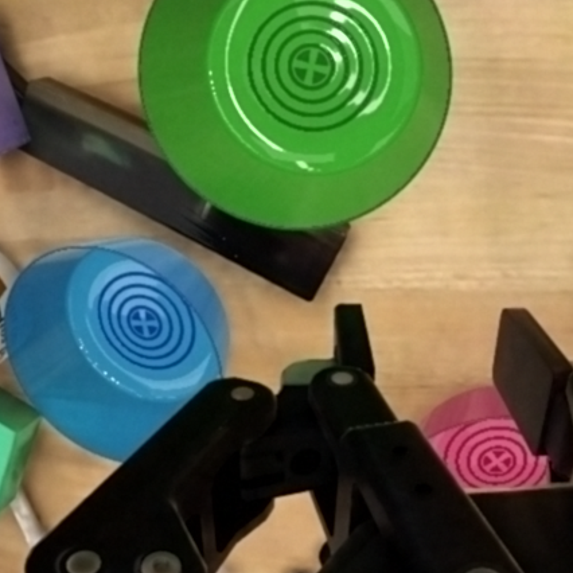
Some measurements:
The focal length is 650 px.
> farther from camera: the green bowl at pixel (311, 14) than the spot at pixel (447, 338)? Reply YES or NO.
NO.
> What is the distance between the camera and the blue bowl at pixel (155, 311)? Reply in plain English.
Roughly 13.2 in from the viewpoint.
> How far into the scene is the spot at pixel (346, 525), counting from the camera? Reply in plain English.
3.9 in.
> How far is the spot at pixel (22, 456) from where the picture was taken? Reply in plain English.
That's 15.1 in.
